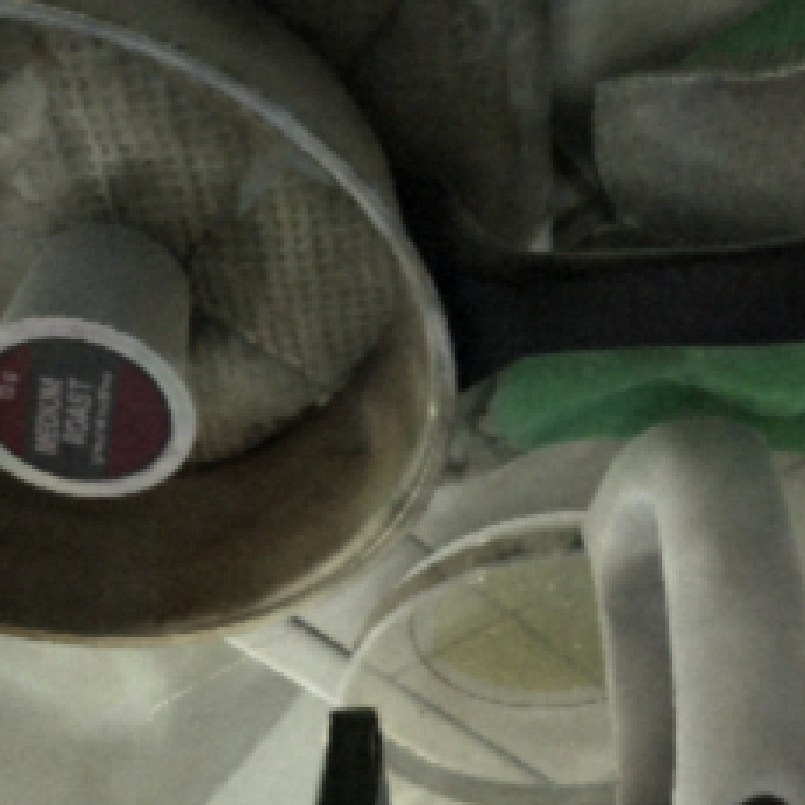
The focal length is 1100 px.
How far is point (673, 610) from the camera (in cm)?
23.2
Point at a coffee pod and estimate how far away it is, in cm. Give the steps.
Location: (117, 292)
Edge pixels: (73, 228), (73, 496)
Apparent size = 496 - 228 = 268 px
Real size ≈ 5.9 cm
Depth = focal length × real size / apparent size = 1100 × 5.9 / 268 = 24.2 cm
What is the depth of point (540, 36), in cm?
22.1
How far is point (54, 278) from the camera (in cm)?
23.1
